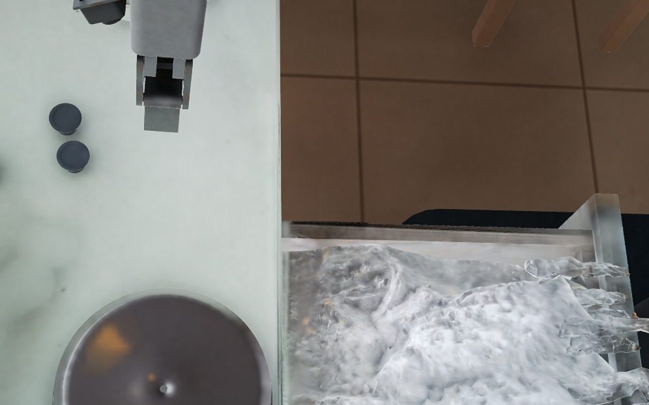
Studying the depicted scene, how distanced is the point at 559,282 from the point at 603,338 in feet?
0.20

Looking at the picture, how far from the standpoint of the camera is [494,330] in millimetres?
790

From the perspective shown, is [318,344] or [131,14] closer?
[131,14]

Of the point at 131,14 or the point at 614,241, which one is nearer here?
the point at 131,14

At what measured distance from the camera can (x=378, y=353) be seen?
833mm

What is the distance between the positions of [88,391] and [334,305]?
21.4cm

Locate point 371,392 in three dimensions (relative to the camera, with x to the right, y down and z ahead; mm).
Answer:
(36, 145, 796)

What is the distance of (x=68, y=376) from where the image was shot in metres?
0.71

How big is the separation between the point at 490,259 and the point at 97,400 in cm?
39.8

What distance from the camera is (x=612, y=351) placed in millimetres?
844

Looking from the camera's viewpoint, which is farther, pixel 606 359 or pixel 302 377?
pixel 606 359

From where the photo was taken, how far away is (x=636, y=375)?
83.8 cm

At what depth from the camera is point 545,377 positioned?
0.81 metres

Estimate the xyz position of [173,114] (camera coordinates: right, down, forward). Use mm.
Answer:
(-102, -60, 702)

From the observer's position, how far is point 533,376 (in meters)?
0.81

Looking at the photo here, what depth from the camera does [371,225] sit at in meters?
0.89

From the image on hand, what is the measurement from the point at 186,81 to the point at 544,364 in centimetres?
37.6

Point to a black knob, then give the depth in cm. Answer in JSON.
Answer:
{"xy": [70, 122], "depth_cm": 80.0}
